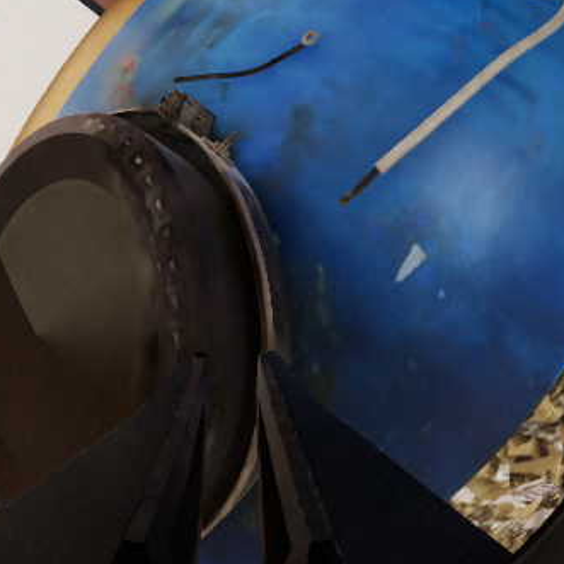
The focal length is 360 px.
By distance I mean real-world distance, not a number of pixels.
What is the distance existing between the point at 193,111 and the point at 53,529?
203mm

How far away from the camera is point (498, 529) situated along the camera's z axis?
0.644 m

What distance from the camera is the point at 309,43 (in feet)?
0.597

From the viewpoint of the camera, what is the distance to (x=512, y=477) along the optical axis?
24.53 inches

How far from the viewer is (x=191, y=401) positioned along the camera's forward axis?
0.213 ft

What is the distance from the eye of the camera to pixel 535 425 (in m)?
0.561

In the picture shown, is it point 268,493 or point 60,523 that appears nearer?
point 60,523

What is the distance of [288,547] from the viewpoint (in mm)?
67

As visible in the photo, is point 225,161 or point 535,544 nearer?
point 535,544

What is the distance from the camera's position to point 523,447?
1.958ft

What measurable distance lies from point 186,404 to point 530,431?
797 mm

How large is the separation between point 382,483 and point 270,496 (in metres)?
0.044

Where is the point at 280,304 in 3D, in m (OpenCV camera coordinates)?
(-0.001, 0.010, 0.159)

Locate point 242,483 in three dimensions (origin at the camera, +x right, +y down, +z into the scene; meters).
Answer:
(-0.014, 0.084, 0.134)

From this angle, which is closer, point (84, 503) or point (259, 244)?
point (84, 503)

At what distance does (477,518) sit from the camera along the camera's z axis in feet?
2.225

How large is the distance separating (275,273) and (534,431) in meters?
0.736

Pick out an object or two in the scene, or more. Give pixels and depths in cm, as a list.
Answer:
- metal band (270,288): 14.9 cm
- white cable (491,70): 10.6 cm
- loose black wire (201,77): 18.8 cm
